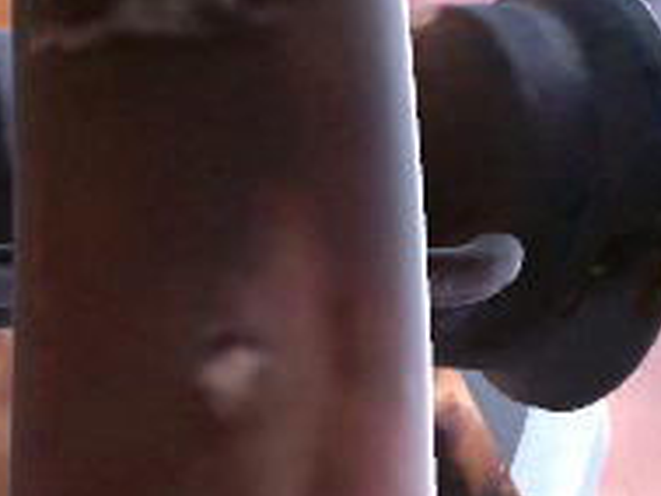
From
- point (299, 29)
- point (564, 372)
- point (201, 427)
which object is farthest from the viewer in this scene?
point (564, 372)

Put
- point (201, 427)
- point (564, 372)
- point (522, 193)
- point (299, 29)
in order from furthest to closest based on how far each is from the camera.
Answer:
1. point (564, 372)
2. point (522, 193)
3. point (299, 29)
4. point (201, 427)

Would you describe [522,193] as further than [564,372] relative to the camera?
No

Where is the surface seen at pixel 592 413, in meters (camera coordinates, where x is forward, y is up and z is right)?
(1.073, -0.135, 0.210)

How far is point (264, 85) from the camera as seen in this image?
0.605 feet

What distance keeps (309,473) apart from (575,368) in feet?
0.75

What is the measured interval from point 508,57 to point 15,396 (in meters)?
0.22

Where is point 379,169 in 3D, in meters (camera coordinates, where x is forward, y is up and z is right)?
(0.192, 0.011, 0.007)

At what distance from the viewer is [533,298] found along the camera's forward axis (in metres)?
0.37

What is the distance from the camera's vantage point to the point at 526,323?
1.232 ft

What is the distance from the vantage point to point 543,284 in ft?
1.21

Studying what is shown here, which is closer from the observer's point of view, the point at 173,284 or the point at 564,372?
the point at 173,284

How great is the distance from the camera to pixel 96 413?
17.1 cm

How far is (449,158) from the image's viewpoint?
36.3 cm

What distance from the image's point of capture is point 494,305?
1.209ft

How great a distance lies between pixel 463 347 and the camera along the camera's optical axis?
15.01 inches

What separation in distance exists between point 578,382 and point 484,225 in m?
0.06

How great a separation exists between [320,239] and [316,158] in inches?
0.47

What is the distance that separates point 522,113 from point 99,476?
0.22 metres

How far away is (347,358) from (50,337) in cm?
4.2

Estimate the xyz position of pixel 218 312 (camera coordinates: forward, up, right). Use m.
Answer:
(0.172, -0.009, -0.015)

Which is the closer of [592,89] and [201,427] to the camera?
[201,427]

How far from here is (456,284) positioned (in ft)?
1.10
